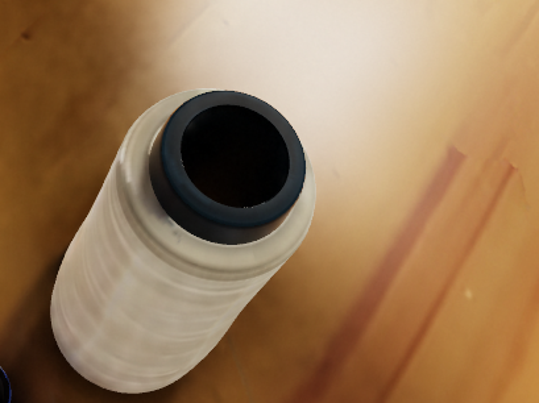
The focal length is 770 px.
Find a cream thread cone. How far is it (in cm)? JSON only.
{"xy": [175, 269], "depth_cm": 16.3}
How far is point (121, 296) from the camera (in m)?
0.188
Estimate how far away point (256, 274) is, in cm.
16.7
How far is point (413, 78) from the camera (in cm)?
36.7
